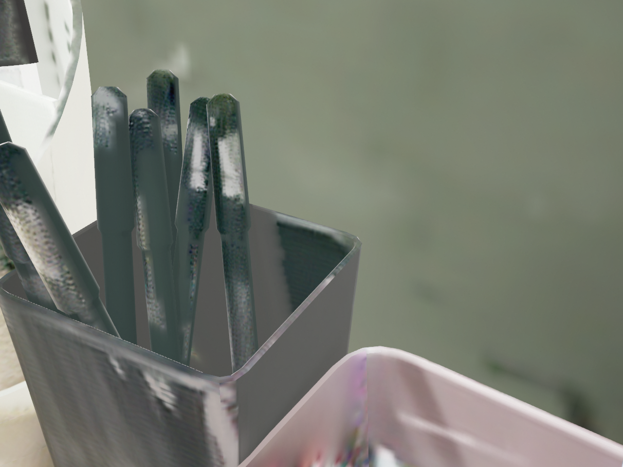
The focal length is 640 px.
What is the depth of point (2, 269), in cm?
20.0
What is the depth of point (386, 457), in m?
0.231
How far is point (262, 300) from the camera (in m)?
0.247
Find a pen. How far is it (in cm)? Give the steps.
Position in the image: (71, 283)
Opposite edges: (29, 257), (71, 235)
Size in the image = √((71 - 29)² + (257 - 235)²) = 47 px
Actual size ≈ 1.2 cm
Depth = focal length · actual size / size in the image = 640 · 1.2 / 47 = 16.3 cm
